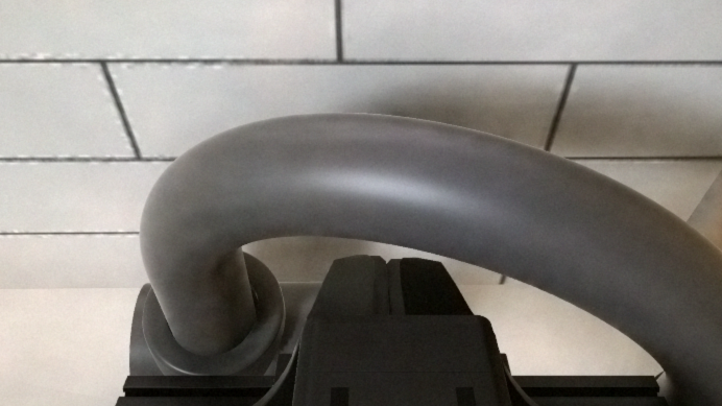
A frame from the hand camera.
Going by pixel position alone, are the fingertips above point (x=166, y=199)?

no

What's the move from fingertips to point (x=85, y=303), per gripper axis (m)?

left: 0.091 m, down: 0.039 m, forward: 0.057 m

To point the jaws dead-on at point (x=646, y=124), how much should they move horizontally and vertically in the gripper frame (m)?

right: 0.060 m, up: 0.036 m

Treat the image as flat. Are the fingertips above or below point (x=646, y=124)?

below

